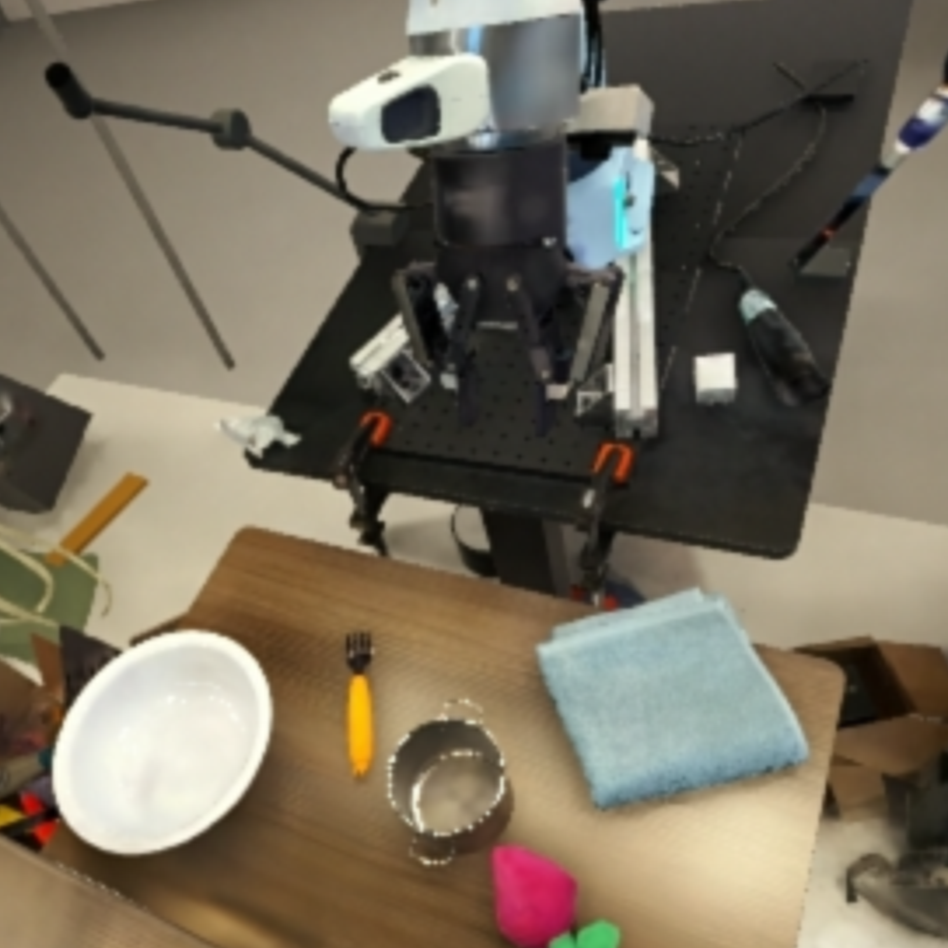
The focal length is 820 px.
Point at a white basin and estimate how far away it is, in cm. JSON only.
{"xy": [127, 781], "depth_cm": 78.4}
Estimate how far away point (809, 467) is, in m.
0.763
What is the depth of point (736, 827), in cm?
63.8
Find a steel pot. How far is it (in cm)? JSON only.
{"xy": [470, 806], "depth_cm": 69.8}
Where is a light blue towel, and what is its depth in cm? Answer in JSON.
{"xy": [669, 655], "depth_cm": 70.2}
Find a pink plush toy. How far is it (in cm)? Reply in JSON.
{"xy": [533, 907], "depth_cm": 60.3}
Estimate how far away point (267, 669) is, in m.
0.828
